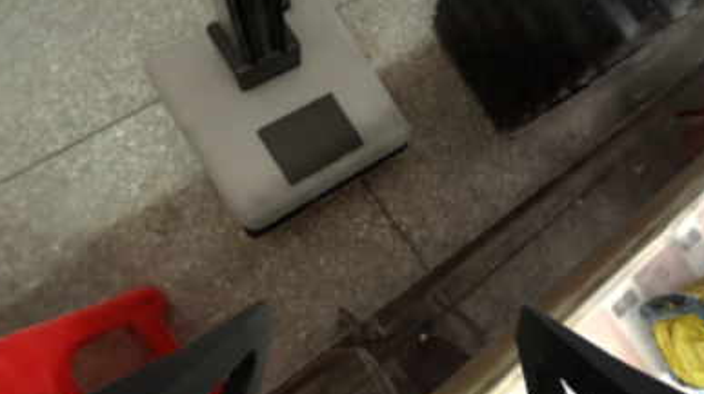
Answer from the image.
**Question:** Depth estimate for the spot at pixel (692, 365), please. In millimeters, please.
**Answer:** The camera is 248 millimeters from the spot at pixel (692, 365).

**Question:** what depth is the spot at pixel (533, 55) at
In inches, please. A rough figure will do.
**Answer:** Roughly 34 inches from the viewpoint.

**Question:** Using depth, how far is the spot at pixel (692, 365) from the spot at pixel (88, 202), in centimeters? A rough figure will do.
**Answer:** Around 117 centimeters, point to point.

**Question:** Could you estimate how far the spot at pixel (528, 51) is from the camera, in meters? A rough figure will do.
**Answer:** 0.87 meters.

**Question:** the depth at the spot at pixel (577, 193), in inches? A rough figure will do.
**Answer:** About 44 inches.

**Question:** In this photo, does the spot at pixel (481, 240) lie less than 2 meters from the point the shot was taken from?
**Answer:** Yep.

